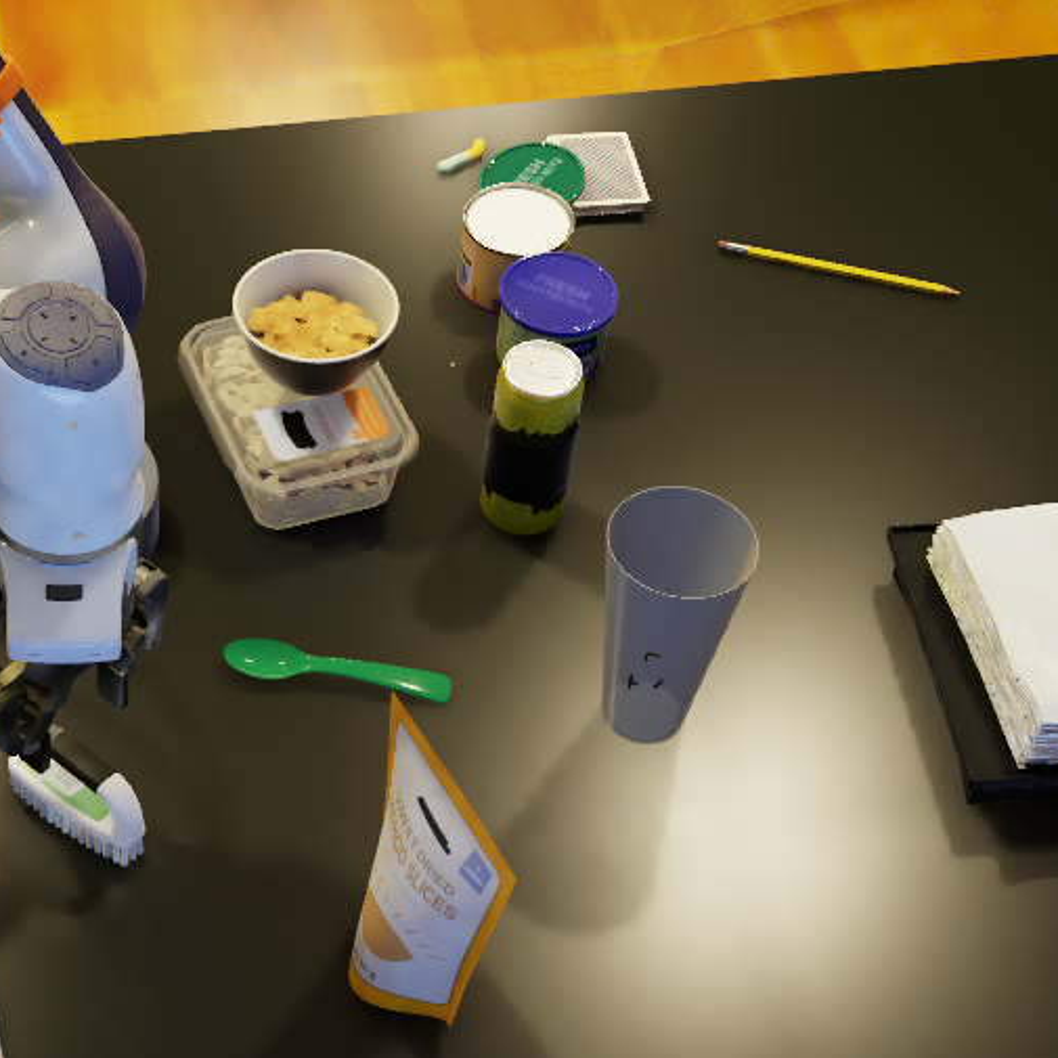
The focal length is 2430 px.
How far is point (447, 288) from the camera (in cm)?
191.9
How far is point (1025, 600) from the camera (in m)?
1.597
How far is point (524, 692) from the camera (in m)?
1.647
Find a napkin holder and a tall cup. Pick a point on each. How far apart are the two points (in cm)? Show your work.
Napkin holder: pixel (981, 759), depth ≈ 156.7 cm
Tall cup: pixel (652, 625), depth ≈ 150.7 cm
Difference in the image plane ≈ 24.0 cm
Depth difference = 156.7 − 150.7 = 6.0 cm
Straight-line distance = √(difference in the image plane² + depth difference²) = √(24.0² + 6.0²) = 24.7 cm
